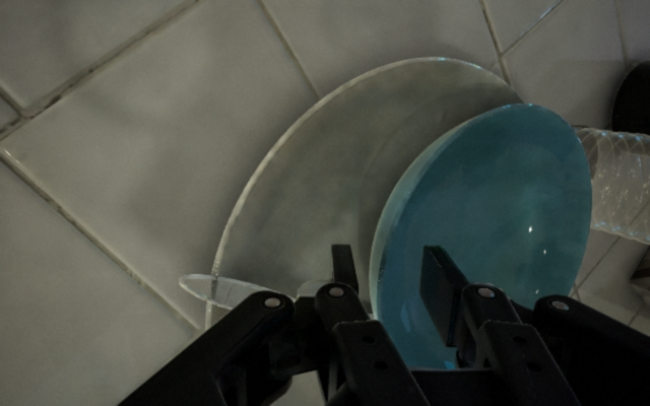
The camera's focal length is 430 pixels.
Looking through the camera, the spot at pixel x=306, y=65 is about 19.5 cm away.
Looking through the camera, the spot at pixel x=185, y=50 is about 16.8 cm away.
Looking through the camera, the white utensil @ x=224, y=297 is about 16.7 cm away.
